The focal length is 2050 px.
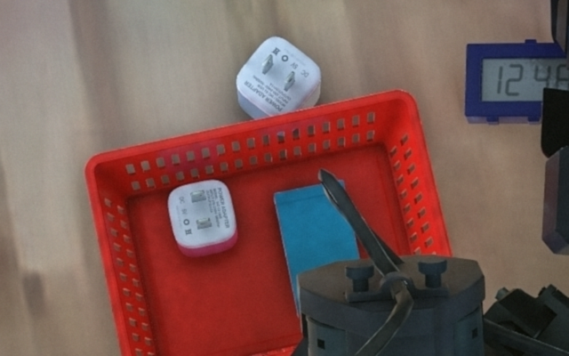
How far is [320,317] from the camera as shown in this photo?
63.9 centimetres

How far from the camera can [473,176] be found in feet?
3.204

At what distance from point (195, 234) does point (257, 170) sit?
58mm

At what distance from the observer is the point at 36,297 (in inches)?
38.05

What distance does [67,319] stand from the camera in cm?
96.4

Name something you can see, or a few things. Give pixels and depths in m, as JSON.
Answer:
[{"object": "adapter", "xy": [280, 79], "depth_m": 0.943}]

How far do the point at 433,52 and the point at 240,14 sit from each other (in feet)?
0.311

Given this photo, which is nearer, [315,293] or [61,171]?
[315,293]

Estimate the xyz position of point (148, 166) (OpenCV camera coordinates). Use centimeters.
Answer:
(-6.5, -0.5, 97.8)

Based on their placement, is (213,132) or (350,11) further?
(350,11)

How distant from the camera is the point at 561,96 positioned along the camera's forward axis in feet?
2.707

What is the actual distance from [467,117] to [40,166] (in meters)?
0.212

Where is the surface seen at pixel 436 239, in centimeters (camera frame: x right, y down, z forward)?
(6.8, 2.8, 91.6)

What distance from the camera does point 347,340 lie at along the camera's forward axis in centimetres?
62.9

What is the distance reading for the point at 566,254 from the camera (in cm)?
80.2

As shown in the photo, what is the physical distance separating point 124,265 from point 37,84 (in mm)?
108

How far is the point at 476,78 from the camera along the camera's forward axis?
900 mm

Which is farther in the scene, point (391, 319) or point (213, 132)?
point (213, 132)
